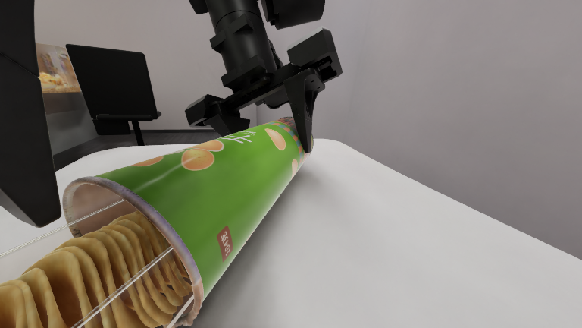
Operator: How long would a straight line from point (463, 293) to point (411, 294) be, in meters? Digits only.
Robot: 0.033
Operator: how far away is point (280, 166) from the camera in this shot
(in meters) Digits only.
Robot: 0.130
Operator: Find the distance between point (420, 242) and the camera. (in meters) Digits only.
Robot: 0.141
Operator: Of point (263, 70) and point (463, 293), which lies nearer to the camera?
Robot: point (463, 293)
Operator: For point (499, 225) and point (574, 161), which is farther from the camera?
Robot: point (574, 161)
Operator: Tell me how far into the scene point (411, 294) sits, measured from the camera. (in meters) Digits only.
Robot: 0.102
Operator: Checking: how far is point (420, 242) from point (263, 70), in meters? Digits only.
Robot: 0.212
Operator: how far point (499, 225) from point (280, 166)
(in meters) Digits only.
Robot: 0.218
